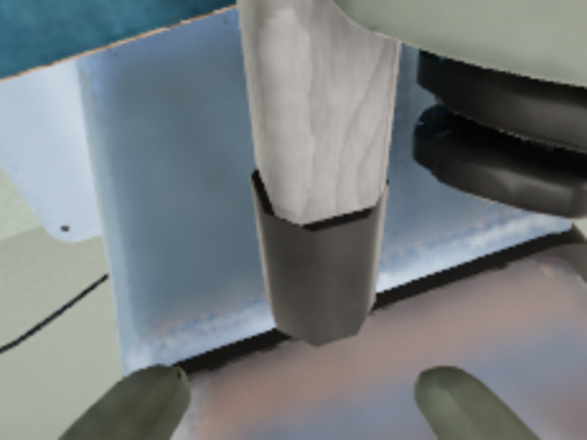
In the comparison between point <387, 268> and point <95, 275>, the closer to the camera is point <387, 268>.
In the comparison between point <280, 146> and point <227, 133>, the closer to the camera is point <280, 146>.
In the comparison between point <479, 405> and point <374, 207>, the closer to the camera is point <479, 405>.
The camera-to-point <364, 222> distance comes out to 12.3 centimeters.
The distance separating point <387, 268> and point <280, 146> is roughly 15.3 centimeters.
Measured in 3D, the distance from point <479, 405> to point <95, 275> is 136.5 centimeters.
